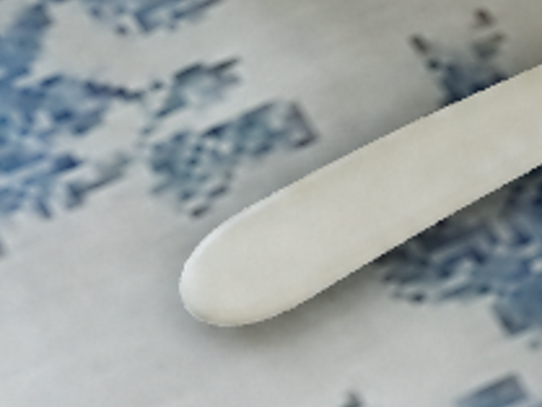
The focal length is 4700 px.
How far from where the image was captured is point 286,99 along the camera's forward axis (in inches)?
21.39

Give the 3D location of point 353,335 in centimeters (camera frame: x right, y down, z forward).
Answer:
(0.9, 1.5, 52.5)

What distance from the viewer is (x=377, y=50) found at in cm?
54.6

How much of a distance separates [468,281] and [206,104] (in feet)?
0.128

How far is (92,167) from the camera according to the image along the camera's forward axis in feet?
1.770

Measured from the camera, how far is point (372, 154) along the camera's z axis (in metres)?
0.531

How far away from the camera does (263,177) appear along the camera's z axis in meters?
0.538

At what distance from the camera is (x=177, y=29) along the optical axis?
550 millimetres

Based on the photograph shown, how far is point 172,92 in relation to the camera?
54.5cm

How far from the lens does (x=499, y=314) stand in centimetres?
52.6

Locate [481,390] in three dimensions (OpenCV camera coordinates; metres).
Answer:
(0.023, 0.021, 0.521)

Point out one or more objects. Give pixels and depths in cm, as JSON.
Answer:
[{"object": "white fork", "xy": [444, 162], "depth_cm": 53.0}]
